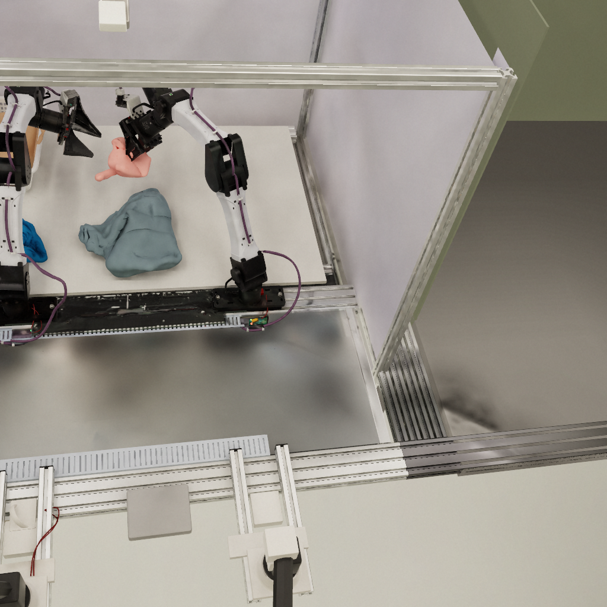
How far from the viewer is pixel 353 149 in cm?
204.4

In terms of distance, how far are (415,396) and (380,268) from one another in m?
0.35

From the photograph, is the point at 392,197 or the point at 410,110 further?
the point at 392,197

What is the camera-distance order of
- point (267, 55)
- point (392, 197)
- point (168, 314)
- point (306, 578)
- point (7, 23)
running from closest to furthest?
1. point (306, 578)
2. point (392, 197)
3. point (168, 314)
4. point (7, 23)
5. point (267, 55)

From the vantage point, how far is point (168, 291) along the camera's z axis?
2.01m

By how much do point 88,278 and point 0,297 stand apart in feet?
0.84

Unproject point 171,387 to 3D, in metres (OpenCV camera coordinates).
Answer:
(-0.333, 0.212, 1.812)

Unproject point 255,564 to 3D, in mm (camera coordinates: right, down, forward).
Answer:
(-103, 557, 1530)

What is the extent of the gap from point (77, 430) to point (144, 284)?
472mm

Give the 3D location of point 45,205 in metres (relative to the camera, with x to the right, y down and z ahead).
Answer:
(-0.765, -0.291, 2.125)

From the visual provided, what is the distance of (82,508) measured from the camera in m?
1.60

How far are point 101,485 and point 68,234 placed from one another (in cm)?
78.4

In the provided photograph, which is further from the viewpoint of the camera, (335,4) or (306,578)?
(335,4)

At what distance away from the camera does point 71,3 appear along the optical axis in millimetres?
2060

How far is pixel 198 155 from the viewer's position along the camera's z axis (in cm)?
235.2

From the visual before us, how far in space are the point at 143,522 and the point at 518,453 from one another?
3.106 ft

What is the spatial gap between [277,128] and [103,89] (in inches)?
23.15

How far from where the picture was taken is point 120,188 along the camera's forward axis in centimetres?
221.2

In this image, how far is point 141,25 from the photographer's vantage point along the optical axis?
2.15m

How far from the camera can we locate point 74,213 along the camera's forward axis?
6.965ft

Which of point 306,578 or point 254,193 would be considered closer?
point 306,578

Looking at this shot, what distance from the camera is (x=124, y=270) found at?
6.430 feet

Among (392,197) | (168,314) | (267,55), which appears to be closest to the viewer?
(392,197)
